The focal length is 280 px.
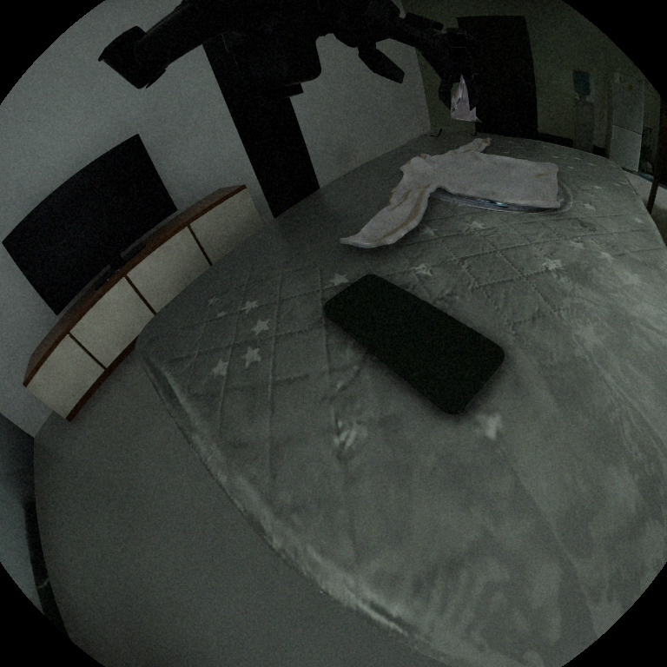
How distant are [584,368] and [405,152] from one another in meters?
0.708

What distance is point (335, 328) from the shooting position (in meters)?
0.251

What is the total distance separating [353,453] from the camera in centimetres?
17.1

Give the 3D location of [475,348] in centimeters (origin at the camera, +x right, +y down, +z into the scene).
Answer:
(10.3, 1.1, 18.4)

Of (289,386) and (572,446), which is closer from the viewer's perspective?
(572,446)

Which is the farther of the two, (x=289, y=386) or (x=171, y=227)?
(x=171, y=227)

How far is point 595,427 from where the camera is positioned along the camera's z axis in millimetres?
123

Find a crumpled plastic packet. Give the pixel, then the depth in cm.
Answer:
(460, 95), 36.0 cm

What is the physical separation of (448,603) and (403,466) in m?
0.093

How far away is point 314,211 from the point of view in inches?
17.98

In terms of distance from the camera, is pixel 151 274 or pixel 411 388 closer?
pixel 411 388

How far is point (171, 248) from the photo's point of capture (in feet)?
4.788

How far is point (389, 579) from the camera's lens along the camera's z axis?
110 millimetres

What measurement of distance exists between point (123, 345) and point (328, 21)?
1852 mm

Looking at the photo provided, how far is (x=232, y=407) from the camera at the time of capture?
221mm

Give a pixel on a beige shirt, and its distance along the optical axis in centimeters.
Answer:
(479, 168), 44.1 centimeters

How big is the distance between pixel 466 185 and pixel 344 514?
1.594ft

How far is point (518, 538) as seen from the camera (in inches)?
4.05

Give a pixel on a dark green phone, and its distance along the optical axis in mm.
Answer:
(454,381), 173 mm

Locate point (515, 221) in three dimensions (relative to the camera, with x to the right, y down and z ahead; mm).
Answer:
(244, -150, 298)
